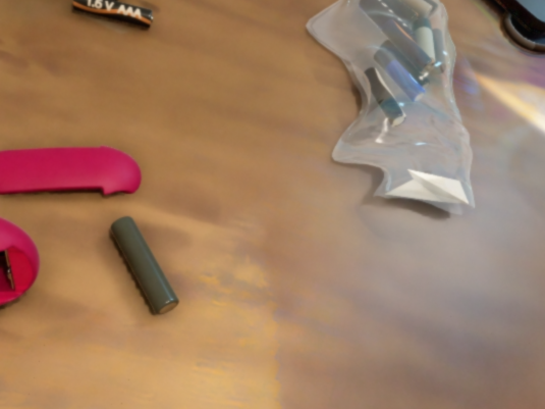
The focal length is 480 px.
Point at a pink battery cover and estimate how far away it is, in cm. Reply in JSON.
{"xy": [107, 176], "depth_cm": 21.2}
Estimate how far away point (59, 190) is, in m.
0.206
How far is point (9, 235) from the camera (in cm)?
15.7
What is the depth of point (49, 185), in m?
0.204
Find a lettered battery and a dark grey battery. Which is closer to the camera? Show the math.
Lettered battery: at (117, 11), depth ~ 27.5 cm
Dark grey battery: at (121, 227), depth ~ 19.7 cm
Comparison: 19.7 < 27.5
Closer to the camera: dark grey battery
